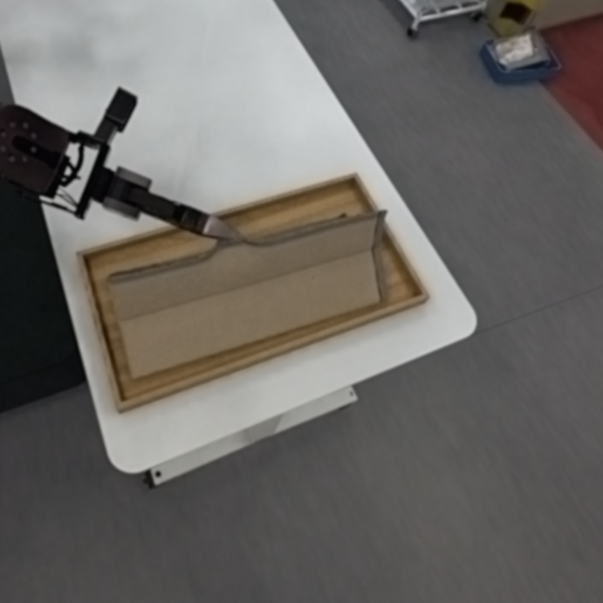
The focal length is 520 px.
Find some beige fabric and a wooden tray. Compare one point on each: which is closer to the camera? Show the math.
Beige fabric: pixel (270, 269), depth ≈ 76.2 cm
Wooden tray: pixel (262, 202), depth ≈ 89.5 cm
Comparison: 76.2 < 89.5
Closer to the camera: beige fabric
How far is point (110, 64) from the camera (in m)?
1.069
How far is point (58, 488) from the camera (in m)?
1.381
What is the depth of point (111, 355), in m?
0.764
